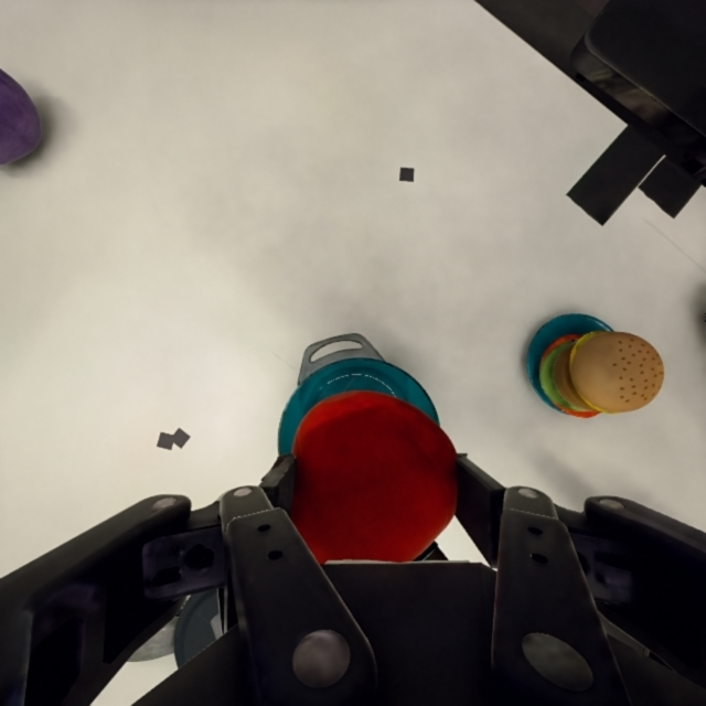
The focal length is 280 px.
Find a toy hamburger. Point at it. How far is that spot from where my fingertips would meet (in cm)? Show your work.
Where the fingertips would meet: pixel (373, 475), depth ≈ 13.0 cm
Toy hamburger: pixel (616, 361), depth ≈ 21.8 cm
Forward = object depth − fingertip depth = 21.8 − 13.0 = 8.8 cm
Right of the fingertips ≈ 19.4 cm
Down from the fingertips ≈ -4.9 cm
Total distance = √(forward² + right² + down²) = √(8.8² + 19.4² + (-4.9)²) = 21.9 cm
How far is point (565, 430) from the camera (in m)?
0.28
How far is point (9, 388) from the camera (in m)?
0.27
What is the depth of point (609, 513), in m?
0.07
